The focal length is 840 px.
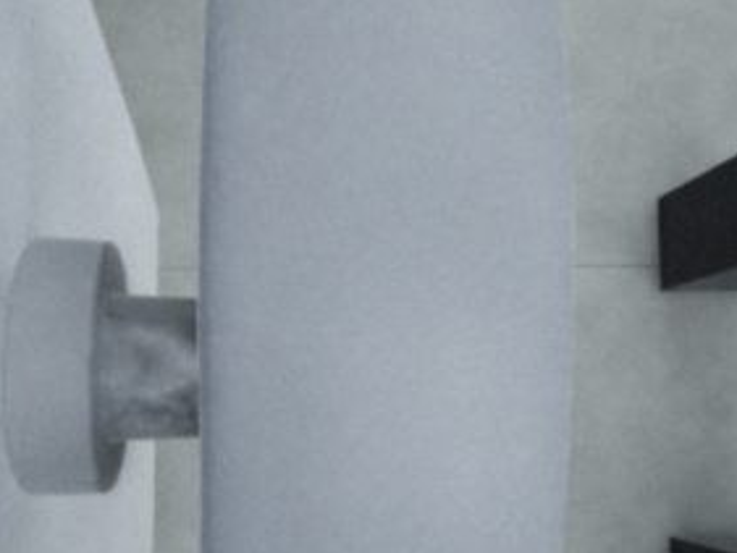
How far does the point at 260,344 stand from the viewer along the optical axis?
8.4 centimetres

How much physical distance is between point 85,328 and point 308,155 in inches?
4.75

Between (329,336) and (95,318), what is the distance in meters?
0.125

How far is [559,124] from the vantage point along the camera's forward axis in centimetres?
9.5

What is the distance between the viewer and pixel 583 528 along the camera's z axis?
1260mm

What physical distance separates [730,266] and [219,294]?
46.06 inches

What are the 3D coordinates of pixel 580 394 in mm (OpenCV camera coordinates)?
(306, 179, 1294)

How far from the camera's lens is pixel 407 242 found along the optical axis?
0.086 metres

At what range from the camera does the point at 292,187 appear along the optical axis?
0.087m

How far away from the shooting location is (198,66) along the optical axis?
1.299 m

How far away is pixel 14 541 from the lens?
0.384 m

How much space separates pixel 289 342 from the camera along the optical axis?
0.276 feet

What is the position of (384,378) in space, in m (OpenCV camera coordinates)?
(0.001, 0.010, 0.084)

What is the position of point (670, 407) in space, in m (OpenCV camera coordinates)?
(0.436, 0.199, 1.310)

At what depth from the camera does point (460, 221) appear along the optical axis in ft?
0.288
